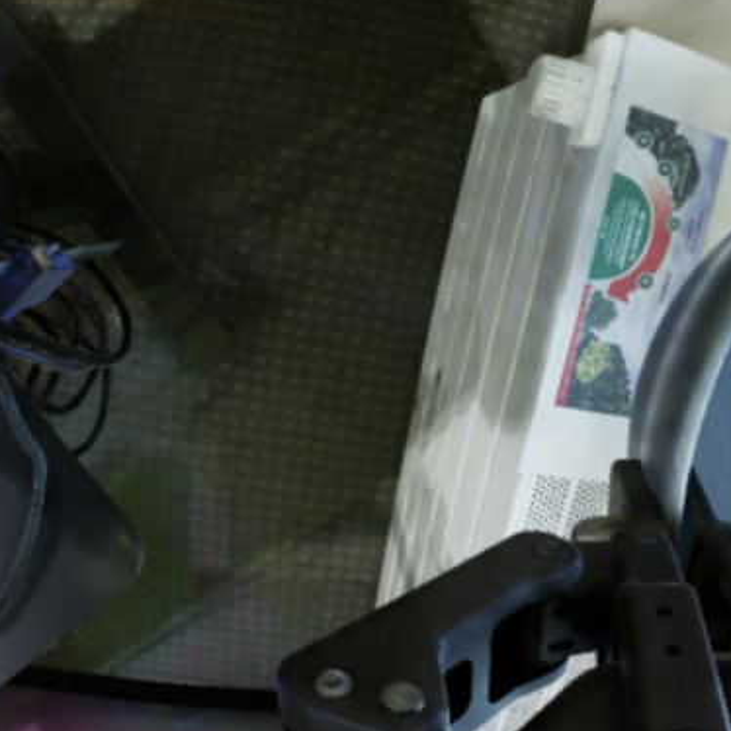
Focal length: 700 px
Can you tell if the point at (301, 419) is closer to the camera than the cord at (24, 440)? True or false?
false
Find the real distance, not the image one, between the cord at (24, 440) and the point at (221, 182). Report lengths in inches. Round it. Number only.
30
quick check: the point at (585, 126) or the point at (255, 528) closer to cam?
point at (585, 126)
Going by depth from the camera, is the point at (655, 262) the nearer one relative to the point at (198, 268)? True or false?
true
